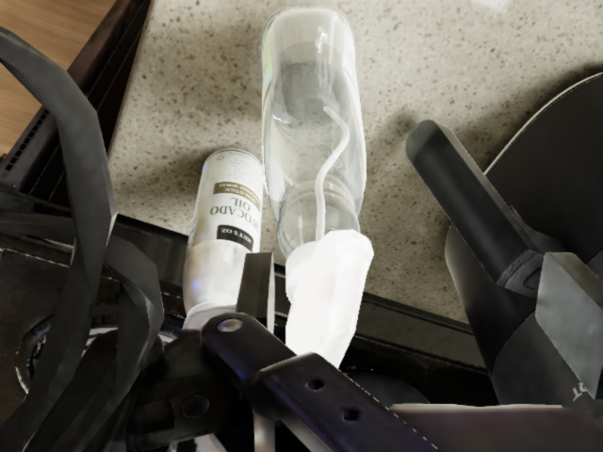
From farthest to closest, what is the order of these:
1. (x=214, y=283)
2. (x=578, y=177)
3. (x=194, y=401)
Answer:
(x=578, y=177) → (x=214, y=283) → (x=194, y=401)

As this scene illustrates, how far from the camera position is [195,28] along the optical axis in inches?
16.71

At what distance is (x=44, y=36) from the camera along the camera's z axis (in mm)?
1302

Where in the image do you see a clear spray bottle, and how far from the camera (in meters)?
[304, 77], 0.317 meters

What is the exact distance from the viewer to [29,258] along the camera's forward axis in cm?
49.6

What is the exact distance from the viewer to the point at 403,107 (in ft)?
1.537

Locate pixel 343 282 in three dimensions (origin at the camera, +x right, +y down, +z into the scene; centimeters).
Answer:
(1.6, 2.2, 22.6)

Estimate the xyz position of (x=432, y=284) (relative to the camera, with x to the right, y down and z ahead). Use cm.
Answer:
(13.6, 6.1, 59.8)

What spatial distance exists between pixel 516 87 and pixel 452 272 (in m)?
0.167

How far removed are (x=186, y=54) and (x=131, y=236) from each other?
17.5 centimetres

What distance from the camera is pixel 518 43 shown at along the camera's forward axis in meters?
0.436

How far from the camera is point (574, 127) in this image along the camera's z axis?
41.7 cm

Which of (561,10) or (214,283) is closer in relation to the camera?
(214,283)

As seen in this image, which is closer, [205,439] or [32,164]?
[32,164]

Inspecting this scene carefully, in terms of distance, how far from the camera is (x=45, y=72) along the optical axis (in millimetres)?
60

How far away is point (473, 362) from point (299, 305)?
396 millimetres

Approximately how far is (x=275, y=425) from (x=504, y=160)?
421 mm

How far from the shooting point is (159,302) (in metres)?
0.067
